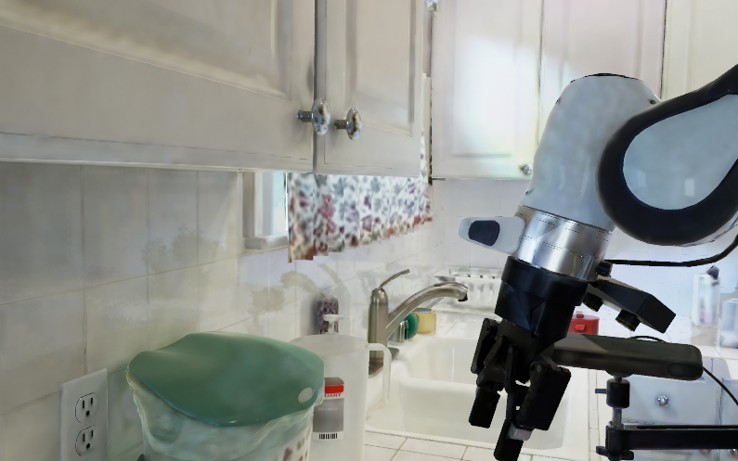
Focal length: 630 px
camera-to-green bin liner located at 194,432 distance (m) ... 0.688
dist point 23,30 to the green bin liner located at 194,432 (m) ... 0.513
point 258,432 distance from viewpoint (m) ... 0.722
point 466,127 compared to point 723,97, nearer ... point 723,97
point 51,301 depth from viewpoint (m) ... 0.690
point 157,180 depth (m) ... 0.848
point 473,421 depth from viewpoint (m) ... 0.626
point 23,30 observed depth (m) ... 0.279
